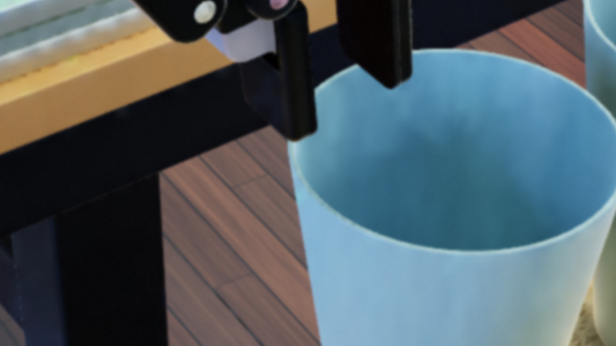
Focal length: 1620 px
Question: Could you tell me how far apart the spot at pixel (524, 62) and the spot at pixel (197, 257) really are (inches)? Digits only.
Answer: 59.9

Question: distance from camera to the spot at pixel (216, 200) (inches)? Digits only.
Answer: 80.1

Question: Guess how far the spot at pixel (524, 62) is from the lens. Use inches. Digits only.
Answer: 17.6

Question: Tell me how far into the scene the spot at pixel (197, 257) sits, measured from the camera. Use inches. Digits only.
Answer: 76.8

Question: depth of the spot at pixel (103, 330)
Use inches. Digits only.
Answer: 35.6

